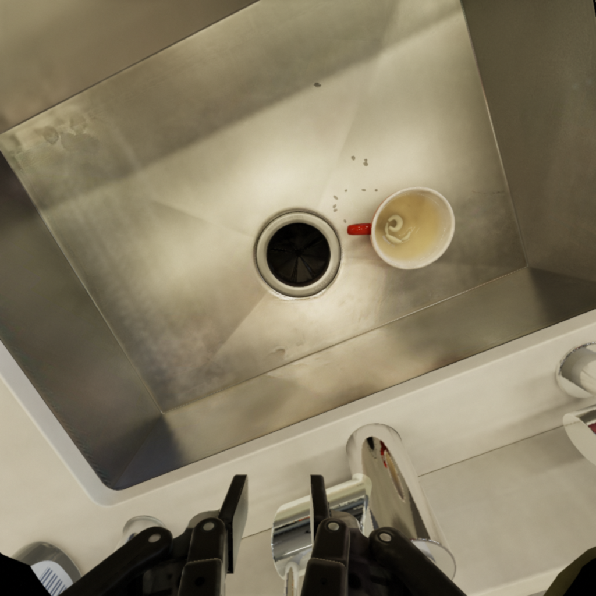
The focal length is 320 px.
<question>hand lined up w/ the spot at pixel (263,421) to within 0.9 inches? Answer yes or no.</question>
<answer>no</answer>
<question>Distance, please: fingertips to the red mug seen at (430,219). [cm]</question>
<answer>32.5 centimeters, roughly.</answer>
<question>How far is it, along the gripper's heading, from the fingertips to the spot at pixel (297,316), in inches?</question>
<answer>The spot at pixel (297,316): 11.2 inches.</answer>
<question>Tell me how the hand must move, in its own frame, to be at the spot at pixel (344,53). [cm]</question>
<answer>The gripper should go 6.4 centimeters right, 39.2 centimeters up and 19.2 centimeters forward.</answer>
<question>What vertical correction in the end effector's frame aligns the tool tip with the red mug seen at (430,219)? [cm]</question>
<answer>You'd move 19.9 centimeters up.</answer>
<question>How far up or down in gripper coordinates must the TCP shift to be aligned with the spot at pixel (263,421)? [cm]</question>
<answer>The gripper's vertical error to the spot at pixel (263,421), expressed in its own frame, is 2.7 centimeters down.</answer>
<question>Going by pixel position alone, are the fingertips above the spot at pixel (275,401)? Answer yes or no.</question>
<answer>No.</answer>
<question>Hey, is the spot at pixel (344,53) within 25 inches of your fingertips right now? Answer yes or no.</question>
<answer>yes</answer>
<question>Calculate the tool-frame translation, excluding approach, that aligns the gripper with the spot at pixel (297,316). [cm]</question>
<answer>Aligning the claw with the spot at pixel (297,316) in the gripper frame takes 0.9 centimeters right and 8.5 centimeters up.</answer>
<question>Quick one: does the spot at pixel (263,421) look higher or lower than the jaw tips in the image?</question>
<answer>The spot at pixel (263,421) is higher in the image.</answer>
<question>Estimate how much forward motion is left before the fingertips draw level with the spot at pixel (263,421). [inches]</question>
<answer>7.2 inches more.</answer>
